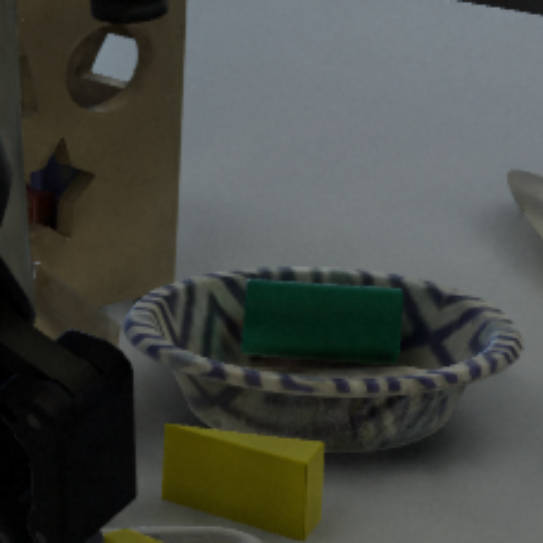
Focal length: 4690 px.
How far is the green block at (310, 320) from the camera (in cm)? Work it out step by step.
True span: about 6.1 cm
Edge pixels: (243, 316), (402, 326)
Span in pixels = sqrt((402 - 243)^2 + (326 - 316)^2) = 159 px
Depth = focal length * true span / span in pixels = 4690 * 6.1 / 159 = 179.9 cm
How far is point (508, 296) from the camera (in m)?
1.952
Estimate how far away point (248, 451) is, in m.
1.670
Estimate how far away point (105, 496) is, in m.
1.173
